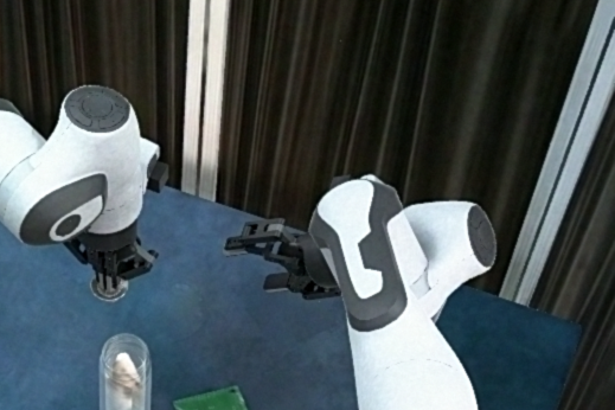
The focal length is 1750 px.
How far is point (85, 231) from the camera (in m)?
1.95
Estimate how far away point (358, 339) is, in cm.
169.5
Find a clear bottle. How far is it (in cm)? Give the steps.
Position in the image: (115, 395)
Endpoints: (99, 392), (150, 392)
Apparent size = 150 - 99 = 51 px
Physical size ≈ 6.1 cm
Distance from the camera = focal length · physical size / apparent size = 1750 · 6.1 / 51 = 209.3 cm
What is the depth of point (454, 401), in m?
1.59
